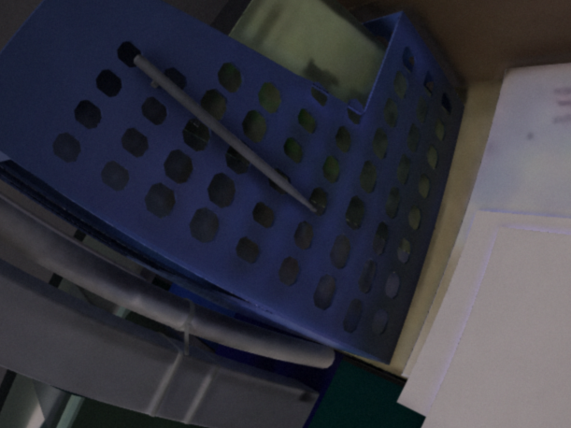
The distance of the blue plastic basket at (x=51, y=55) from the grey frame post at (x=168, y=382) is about 8 inches.
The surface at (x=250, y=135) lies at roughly 9 inches from the camera.
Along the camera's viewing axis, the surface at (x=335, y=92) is 11 inches out.
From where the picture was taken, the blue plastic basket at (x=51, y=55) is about 6 inches away.
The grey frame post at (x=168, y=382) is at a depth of 10 inches.
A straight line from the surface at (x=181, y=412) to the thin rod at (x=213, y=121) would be 7 inches long.
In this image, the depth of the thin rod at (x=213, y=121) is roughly 8 inches.
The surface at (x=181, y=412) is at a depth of 10 inches.
